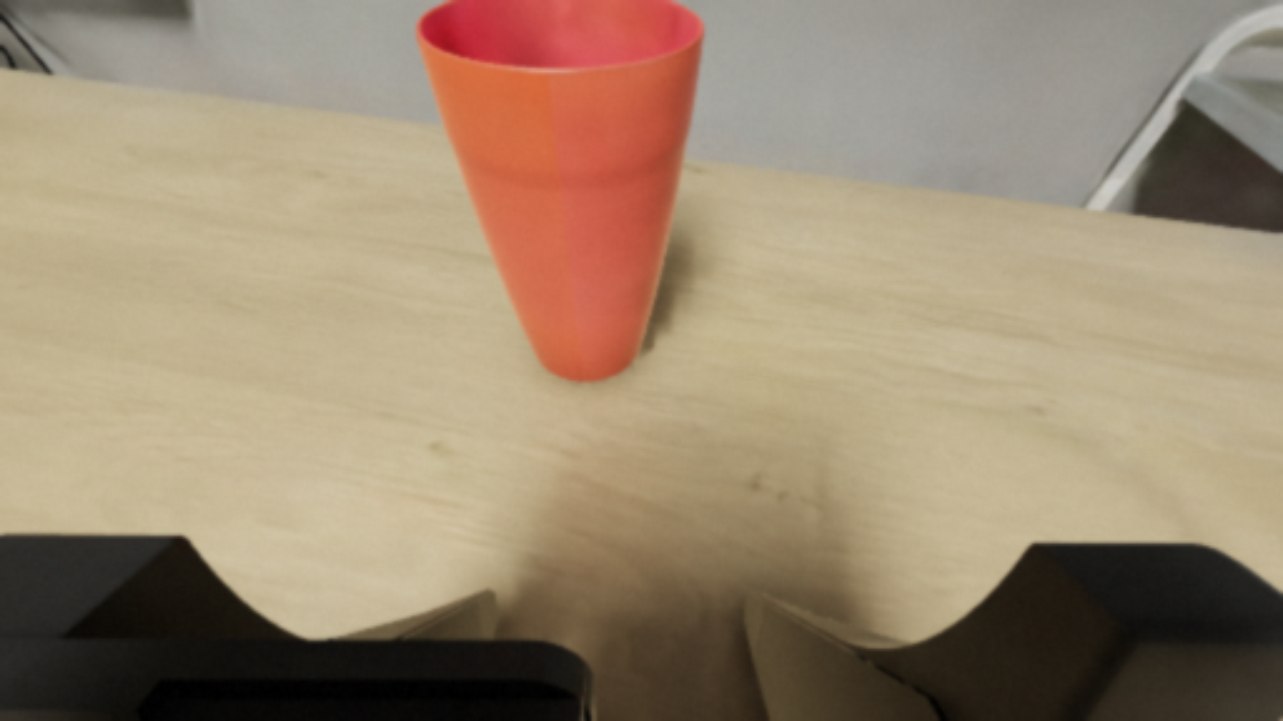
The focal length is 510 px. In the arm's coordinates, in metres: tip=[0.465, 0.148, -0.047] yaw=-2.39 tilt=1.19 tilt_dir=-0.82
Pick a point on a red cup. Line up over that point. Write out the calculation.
Red cup: at (577, 86)
Spot straight below the gripper: (622, 616)
Gap right in the image: about -0.012 m
Gap up in the image: about 0.081 m
Image right, in the arm's axes = (cos(yaw), sin(yaw)) = (cos(-2.39), sin(-2.39)) = (-0.731, -0.683)
Image up, in the arm's axes = (-sin(yaw), cos(yaw)) = (0.683, -0.731)
Move = gap right * image right + gap up * image up = -0.012 * (-0.731, -0.683) + 0.081 * (0.683, -0.731) = (0.064, -0.051) m
Target = tip + move = (0.465, 0.148) + (0.064, -0.051) = (0.529, 0.097) m
Length of the move = sqrt(0.064^2 + (-0.051)^2) = 0.082 m
Lined up already (within 0.02 m)? 0.082 >= 0.02, so no
